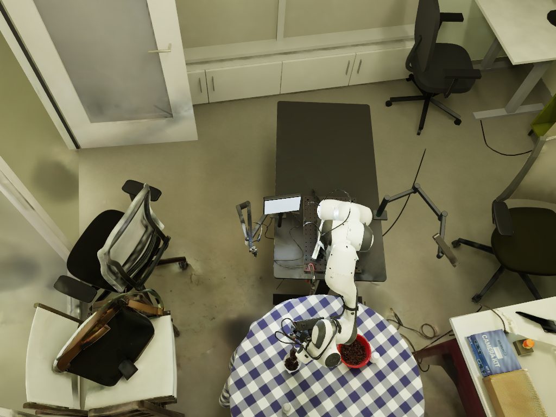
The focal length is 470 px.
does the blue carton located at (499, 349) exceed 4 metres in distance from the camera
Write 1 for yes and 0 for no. 0
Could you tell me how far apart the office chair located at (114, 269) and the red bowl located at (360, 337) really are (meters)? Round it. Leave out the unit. 1.3
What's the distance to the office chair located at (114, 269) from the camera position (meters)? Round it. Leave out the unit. 2.6
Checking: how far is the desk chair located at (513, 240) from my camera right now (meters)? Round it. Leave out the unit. 3.0
